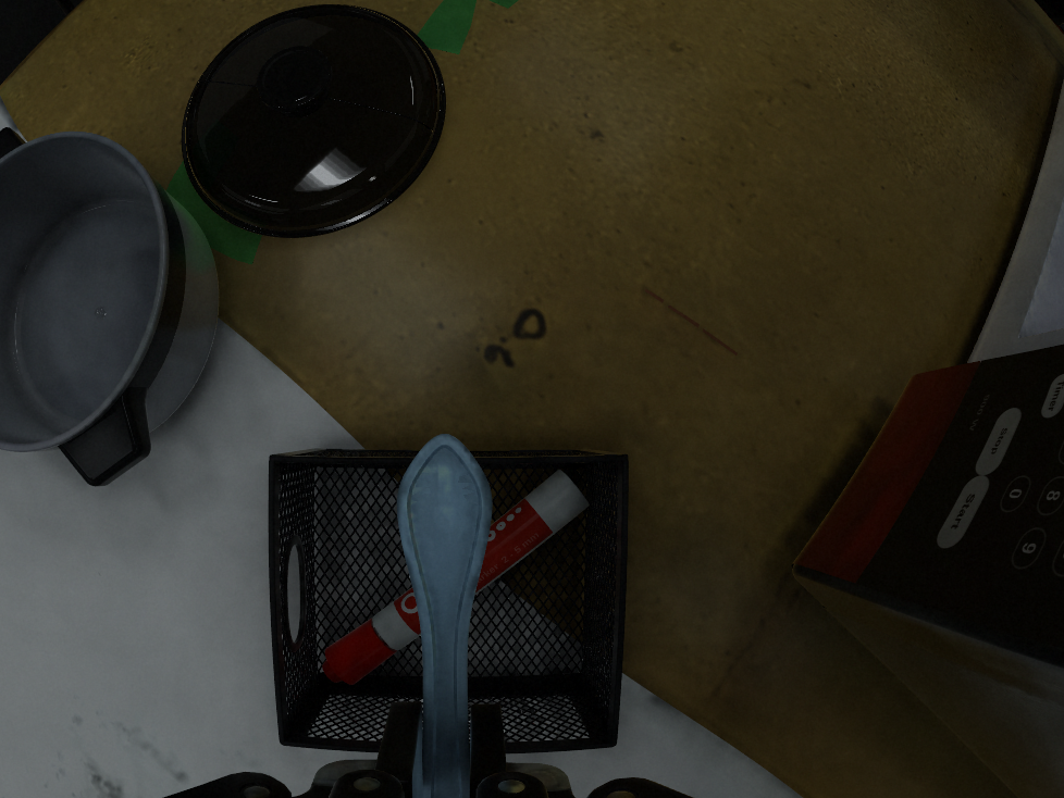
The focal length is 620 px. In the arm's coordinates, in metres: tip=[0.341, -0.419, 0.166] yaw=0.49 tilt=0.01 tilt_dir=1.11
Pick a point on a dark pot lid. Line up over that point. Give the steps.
Dark pot lid: pixel (343, 140)
Going straight down, the gripper lands at: (452, 618)
Error right in the picture ≈ -0.043 m
Error up in the picture ≈ 0.193 m
Picture right, in the arm's axes = (cos(yaw), sin(yaw)) = (cos(0.49), sin(0.49)) = (0.882, 0.471)
Picture up, in the arm's axes = (-sin(yaw), cos(yaw)) = (-0.471, 0.882)
Move = error right · picture right + error up · picture up = -0.043 · (0.882, 0.471) + 0.193 · (-0.471, 0.882) = (-0.129, 0.150) m
Target = tip + move = (0.341, -0.419) + (-0.129, 0.150) = (0.212, -0.269) m
Distance to move = √((-0.129)² + 0.150²) = 0.198 m
Lined up to begin with (within 0.02 m)? 0.198 ≥ 0.02, so no
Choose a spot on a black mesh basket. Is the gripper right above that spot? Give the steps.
Black mesh basket: pixel (598, 712)
Going straight down, the gripper lands at: (452, 618)
Error right in the picture ≈ 0.053 m
Error up in the picture ≈ -0.027 m
Picture right, in the arm's axes = (cos(yaw), sin(yaw)) = (cos(0.49), sin(0.49)) = (0.882, 0.471)
Picture up, in the arm's axes = (-sin(yaw), cos(yaw)) = (-0.471, 0.882)
Move = error right · picture right + error up · picture up = 0.053 · (0.882, 0.471) + (-0.027) · (-0.471, 0.882) = (0.059, 0.001) m
Target = tip + move = (0.341, -0.419) + (0.059, 0.001) = (0.400, -0.418) m
Distance to move = √(0.059² + 0.001²) = 0.059 m
Lined up (within 0.02 m)? 0.059 ≥ 0.02, so no
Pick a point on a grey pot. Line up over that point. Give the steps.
Grey pot: pixel (36, 253)
Going straight down, the gripper lands at: (452, 618)
Error right in the picture ≈ -0.201 m
Error up in the picture ≈ 0.157 m
Picture right, in the arm's axes = (cos(yaw), sin(yaw)) = (cos(0.49), sin(0.49)) = (0.882, 0.471)
Picture up, in the arm's axes = (-sin(yaw), cos(yaw)) = (-0.471, 0.882)
Move = error right · picture right + error up · picture up = -0.201 · (0.882, 0.471) + 0.157 · (-0.471, 0.882) = (-0.251, 0.044) m
Target = tip + move = (0.341, -0.419) + (-0.251, 0.044) = (0.090, -0.375) m
Distance to move = √((-0.251)² + 0.044²) = 0.255 m
Lined up to begin with (within 0.02 m)? 0.255 ≥ 0.02, so no
